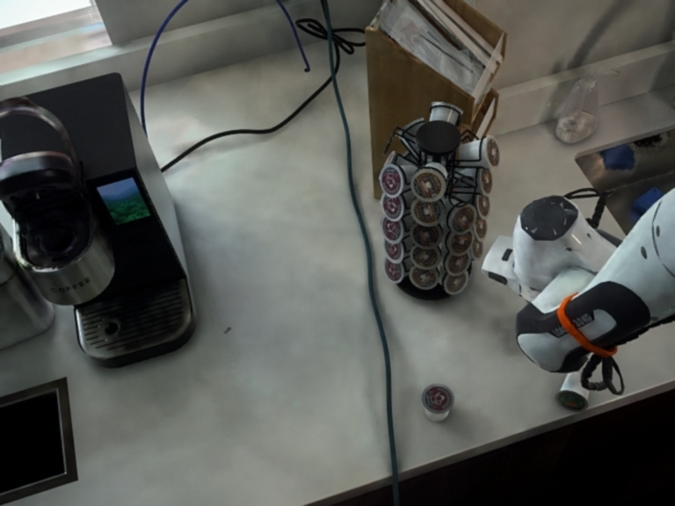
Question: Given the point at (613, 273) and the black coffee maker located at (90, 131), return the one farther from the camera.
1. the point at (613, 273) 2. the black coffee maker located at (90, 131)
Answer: 2. the black coffee maker located at (90, 131)

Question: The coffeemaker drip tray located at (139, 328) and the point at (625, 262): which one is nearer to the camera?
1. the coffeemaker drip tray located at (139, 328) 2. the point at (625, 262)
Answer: 2. the point at (625, 262)

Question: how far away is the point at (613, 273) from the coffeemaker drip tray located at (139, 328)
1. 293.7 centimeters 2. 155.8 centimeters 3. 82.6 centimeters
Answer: 3. 82.6 centimeters

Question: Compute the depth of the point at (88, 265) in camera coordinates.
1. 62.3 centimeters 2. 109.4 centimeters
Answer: 2. 109.4 centimeters

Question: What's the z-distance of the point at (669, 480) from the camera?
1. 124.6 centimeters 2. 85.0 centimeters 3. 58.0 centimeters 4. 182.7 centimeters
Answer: 4. 182.7 centimeters

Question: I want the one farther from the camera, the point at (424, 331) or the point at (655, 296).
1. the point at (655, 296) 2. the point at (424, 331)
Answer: 2. the point at (424, 331)

